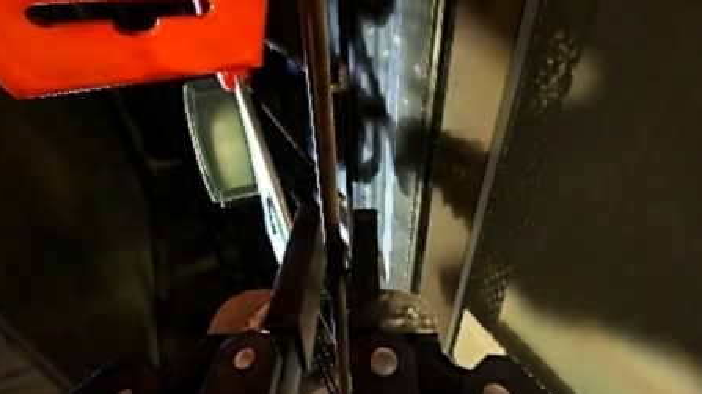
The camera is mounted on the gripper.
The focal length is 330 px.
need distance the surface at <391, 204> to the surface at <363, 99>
0.072 meters
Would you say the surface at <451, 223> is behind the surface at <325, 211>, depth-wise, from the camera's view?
yes
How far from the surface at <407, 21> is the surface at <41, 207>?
0.178 meters
